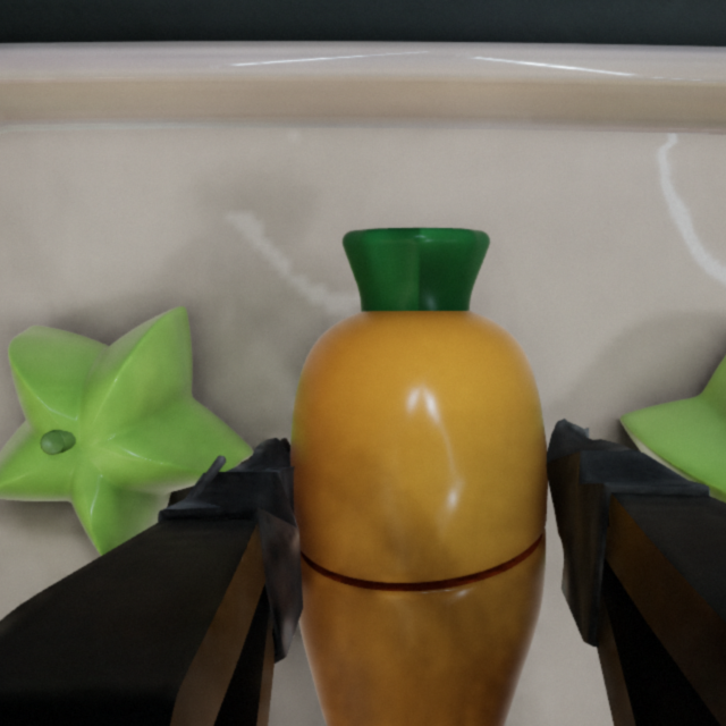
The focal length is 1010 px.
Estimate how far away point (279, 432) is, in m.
0.20
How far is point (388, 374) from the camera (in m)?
0.13
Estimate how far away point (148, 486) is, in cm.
16.9
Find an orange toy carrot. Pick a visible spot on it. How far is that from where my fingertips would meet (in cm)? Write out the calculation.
Where the fingertips would meet: at (420, 457), depth ~ 15.1 cm
Orange toy carrot: at (395, 401), depth ~ 12.7 cm
Forward = object depth - fingertip depth = 12.7 - 15.1 = -2.4 cm
Right of the fingertips ~ -0.5 cm
Down from the fingertips ~ -0.9 cm
Straight-line distance = sqrt(forward**2 + right**2 + down**2) = sqrt((-2.4)**2 + (-0.5)**2 + (-0.9)**2) = 2.6 cm
